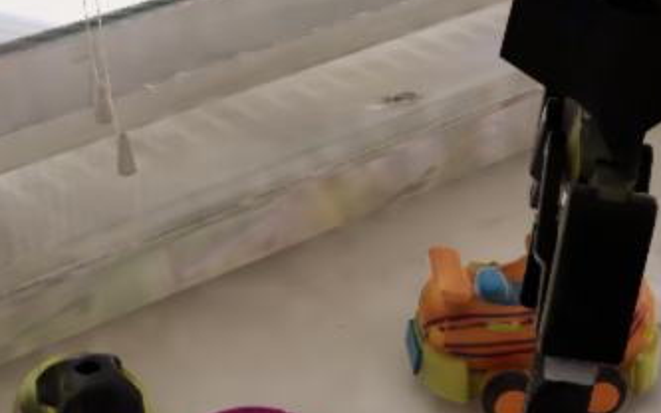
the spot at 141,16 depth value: 41.0 inches.
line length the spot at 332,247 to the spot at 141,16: 6.4 inches.
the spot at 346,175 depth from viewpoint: 43.1 inches.
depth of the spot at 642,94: 23.8 inches.
